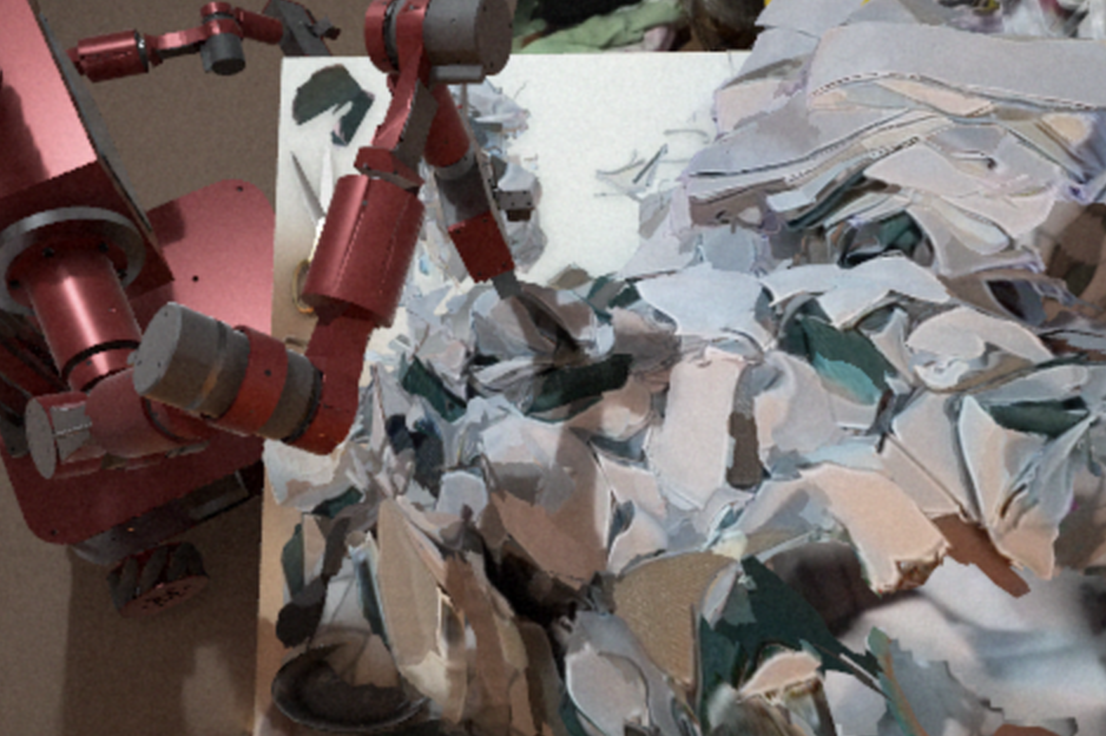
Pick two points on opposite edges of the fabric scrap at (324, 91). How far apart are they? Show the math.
Actual size ≈ 9.7 cm
Edge pixels: (292, 119), (348, 72)
Size in the image = √((348 − 292)² + (119 − 72)²) = 73 px
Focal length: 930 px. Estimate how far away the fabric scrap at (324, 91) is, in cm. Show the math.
Depth = focal length × actual size / size in the image = 930 × 9.7 / 73 = 123.6 cm
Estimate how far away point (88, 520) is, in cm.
156.7
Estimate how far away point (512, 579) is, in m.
0.877
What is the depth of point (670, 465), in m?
0.870
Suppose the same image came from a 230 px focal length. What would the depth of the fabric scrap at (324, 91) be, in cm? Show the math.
Depth = focal length × actual size / size in the image = 230 × 9.7 / 73 = 30.6 cm
